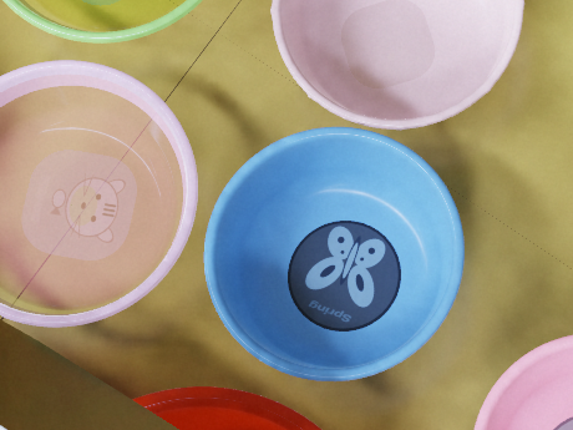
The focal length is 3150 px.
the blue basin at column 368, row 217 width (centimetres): 35
